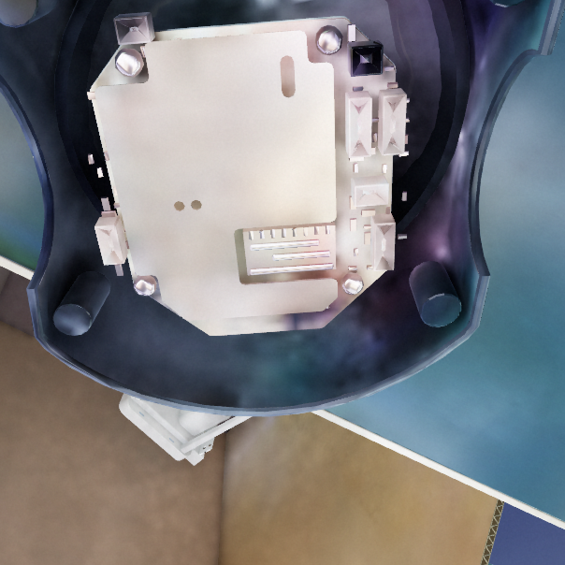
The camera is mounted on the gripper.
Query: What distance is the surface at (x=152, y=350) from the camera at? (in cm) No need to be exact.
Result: 13 centimetres
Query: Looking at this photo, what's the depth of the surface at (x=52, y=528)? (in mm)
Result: 730 millimetres
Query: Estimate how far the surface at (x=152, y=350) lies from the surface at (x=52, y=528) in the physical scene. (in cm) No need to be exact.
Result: 72 centimetres
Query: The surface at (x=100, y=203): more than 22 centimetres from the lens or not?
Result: No
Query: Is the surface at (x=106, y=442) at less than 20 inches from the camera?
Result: No
